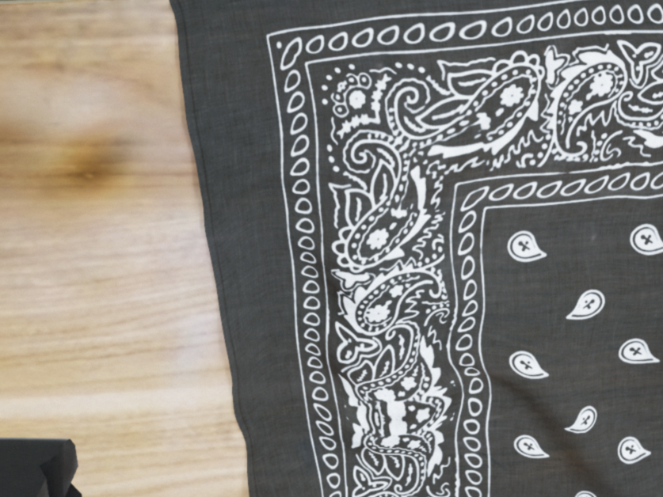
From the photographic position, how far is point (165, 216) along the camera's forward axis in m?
0.414

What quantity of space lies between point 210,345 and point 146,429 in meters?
0.067

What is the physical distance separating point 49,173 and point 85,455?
0.567 feet

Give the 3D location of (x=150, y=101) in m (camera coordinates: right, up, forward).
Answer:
(-0.090, 0.073, 0.391)

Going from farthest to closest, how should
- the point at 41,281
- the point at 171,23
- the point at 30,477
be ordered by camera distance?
the point at 41,281, the point at 171,23, the point at 30,477

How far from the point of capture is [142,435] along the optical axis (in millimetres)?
462

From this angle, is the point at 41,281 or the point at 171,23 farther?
the point at 41,281

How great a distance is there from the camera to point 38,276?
1.382 ft

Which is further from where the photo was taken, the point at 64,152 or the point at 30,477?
the point at 64,152

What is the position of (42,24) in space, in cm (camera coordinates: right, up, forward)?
(-13.9, 10.7, 37.4)

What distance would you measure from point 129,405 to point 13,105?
0.590 feet

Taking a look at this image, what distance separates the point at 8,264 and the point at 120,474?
0.145 metres

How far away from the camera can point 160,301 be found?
1.416ft

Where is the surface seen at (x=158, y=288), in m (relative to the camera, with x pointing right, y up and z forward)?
(-0.095, -0.022, 0.429)

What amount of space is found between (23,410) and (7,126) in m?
0.166

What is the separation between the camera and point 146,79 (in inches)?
15.23

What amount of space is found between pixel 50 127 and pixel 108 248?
0.070 m

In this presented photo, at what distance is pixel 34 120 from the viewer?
390 mm

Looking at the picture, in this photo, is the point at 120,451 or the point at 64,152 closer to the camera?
the point at 64,152

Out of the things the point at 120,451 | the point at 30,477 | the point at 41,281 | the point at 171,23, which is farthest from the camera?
the point at 120,451

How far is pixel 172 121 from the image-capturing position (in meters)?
0.395

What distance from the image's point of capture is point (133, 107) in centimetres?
39.1

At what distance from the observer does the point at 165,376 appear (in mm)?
449
